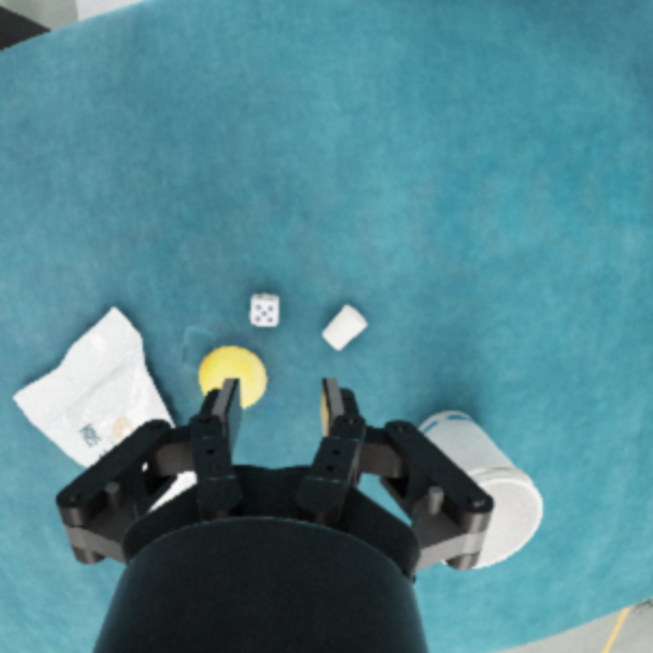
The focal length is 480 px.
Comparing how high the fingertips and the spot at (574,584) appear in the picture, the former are higher.
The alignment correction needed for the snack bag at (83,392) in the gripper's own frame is 151 millimetres to the left and 49 millimetres down.
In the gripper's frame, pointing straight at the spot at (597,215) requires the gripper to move up.
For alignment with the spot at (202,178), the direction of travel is left.
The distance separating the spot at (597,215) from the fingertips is 264 millimetres.
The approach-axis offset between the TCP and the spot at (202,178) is 111 millimetres.
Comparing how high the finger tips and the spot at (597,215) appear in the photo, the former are lower.
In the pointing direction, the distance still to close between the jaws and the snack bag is 101 millimetres.
